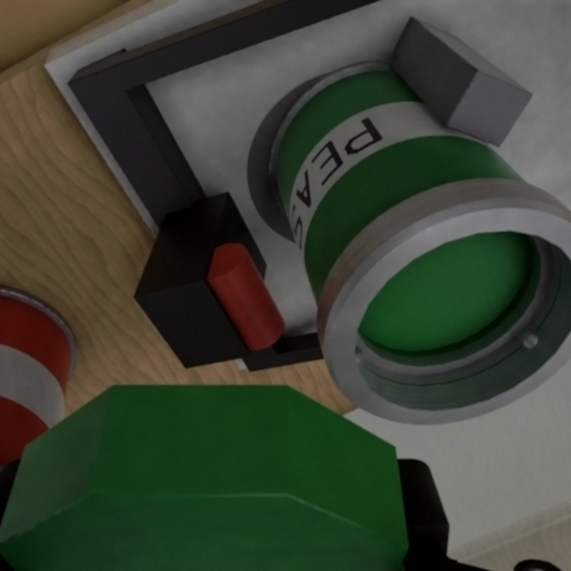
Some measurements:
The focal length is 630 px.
**Question:** Estimate the distance from the camera to the green tin at pixel (398, 204). Tell me briefly.
**Answer:** Estimated at 10.6 cm.

**Question:** Estimate the distance from the camera to point (194, 404). Tell me briefly.
**Answer:** Estimated at 8.6 cm.

**Question:** Estimate the distance from the camera to point (30, 49). Tell me briefly.
**Answer:** Estimated at 16.7 cm.

**Question:** Estimate the distance from the camera to point (11, 135). Tell me briefly.
**Answer:** Estimated at 16.5 cm.

**Question:** Estimate the distance from the camera to point (17, 123). Tell me briefly.
**Answer:** Estimated at 16.3 cm.

**Question:** Estimate the distance from the camera to point (528, 213). Tell me briefly.
**Answer:** Estimated at 10.2 cm.

**Question:** Farther one, point (277, 493) or point (536, 315)? Tell me briefly.
**Answer:** That would be point (536, 315).

**Question:** Work out how far point (17, 123) is from the green tin at pixel (398, 204). Tell me briefly.
**Answer:** Roughly 10.9 cm.

